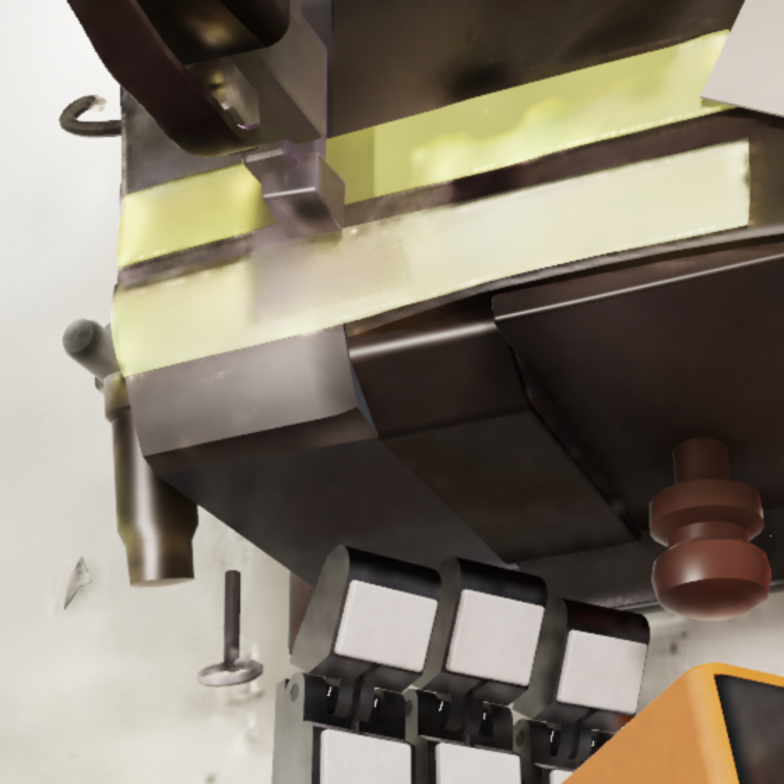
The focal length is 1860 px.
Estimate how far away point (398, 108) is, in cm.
50.6
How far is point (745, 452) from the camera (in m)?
0.541
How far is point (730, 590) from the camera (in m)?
0.513
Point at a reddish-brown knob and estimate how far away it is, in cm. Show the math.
Location: (700, 510)
Edge pixels: (707, 437), (712, 620)
Span in pixels = √((712 - 707)² + (620 - 437)²) = 183 px
Real span ≈ 5.2 cm
Distance = focal length · real span / span in pixels = 1860 · 5.2 / 183 = 52.9 cm
